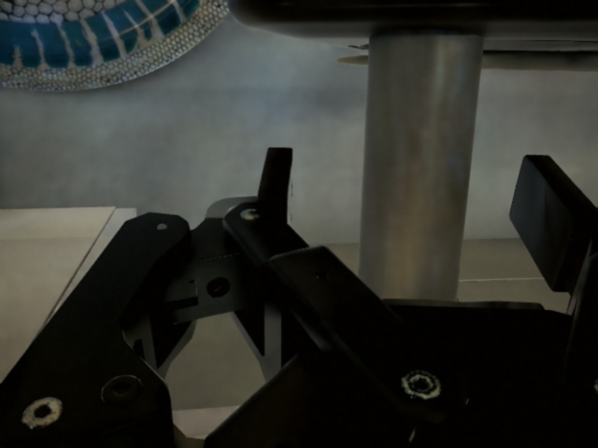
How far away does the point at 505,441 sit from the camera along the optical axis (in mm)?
73

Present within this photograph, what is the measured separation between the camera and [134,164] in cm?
56.0

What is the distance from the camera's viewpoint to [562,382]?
76 mm

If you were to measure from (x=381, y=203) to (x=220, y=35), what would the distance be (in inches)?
17.00

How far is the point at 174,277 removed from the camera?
113 mm

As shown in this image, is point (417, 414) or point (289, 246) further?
point (289, 246)

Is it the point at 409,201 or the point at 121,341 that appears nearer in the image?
the point at 121,341

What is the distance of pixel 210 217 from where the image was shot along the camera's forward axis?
0.128 m

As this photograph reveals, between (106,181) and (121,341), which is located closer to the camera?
(121,341)

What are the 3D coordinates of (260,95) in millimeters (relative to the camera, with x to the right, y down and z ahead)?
(-39, -129, 560)

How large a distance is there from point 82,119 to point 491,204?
447 mm

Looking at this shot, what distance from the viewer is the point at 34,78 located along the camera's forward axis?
0.519 metres

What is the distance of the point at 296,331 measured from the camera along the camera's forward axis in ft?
0.334

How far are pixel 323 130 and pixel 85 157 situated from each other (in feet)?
0.791

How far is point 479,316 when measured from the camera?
9.6cm

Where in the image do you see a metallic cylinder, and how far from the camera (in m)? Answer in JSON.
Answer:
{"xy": [416, 209], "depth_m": 0.153}

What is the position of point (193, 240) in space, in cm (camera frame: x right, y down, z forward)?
(-2.2, 0.3, 11.9)
